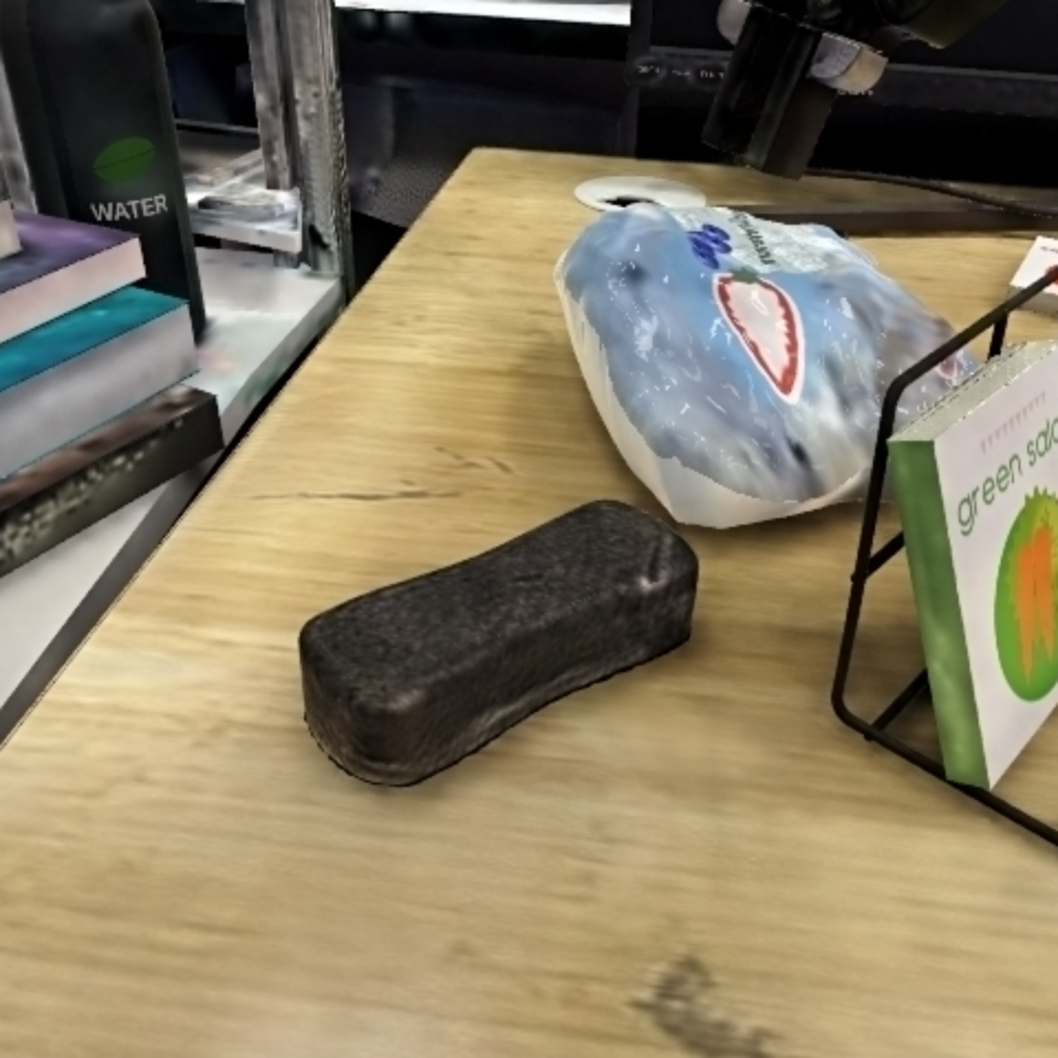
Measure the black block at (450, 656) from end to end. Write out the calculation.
Actual span ≈ 12.9 cm
Opposite edges: (308, 728), (685, 540)
Span in the image = √((685 − 308)² + (728 − 540)²) = 421 px
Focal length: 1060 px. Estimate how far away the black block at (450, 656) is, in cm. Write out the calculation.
Depth = focal length × actual span ÷ span in the image = 1060 × 12.9 ÷ 421 = 32.5 cm
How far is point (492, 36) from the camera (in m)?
0.894
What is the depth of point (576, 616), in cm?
31.2
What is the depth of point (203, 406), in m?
0.517
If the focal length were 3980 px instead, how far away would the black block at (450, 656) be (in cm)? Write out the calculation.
Depth = focal length × actual span ÷ span in the image = 3980 × 12.9 ÷ 421 = 122.0 cm
